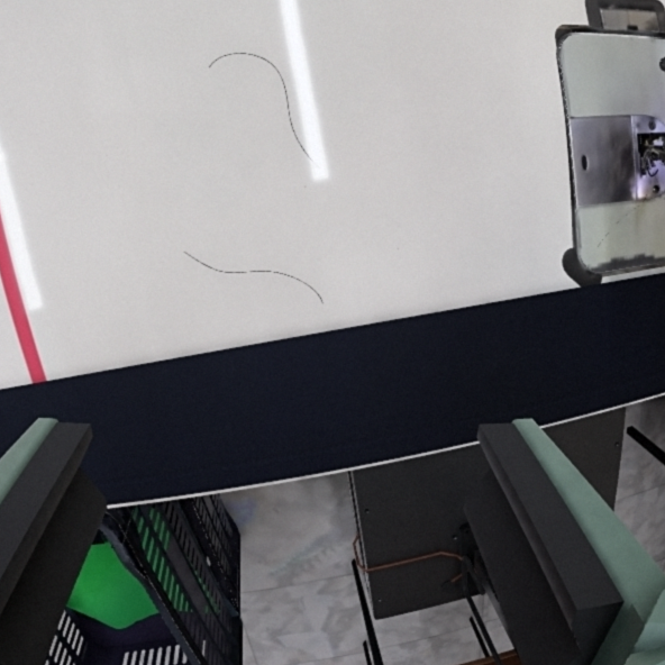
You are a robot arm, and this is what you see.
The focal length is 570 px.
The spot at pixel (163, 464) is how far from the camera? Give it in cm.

38.9 cm

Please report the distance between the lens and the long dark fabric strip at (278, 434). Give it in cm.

39.3 cm

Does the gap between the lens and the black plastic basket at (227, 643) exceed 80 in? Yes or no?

no

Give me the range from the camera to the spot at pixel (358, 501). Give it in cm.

93.3 cm

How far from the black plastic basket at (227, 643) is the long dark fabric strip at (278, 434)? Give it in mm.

781 mm

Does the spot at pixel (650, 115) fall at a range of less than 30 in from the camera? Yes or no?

yes

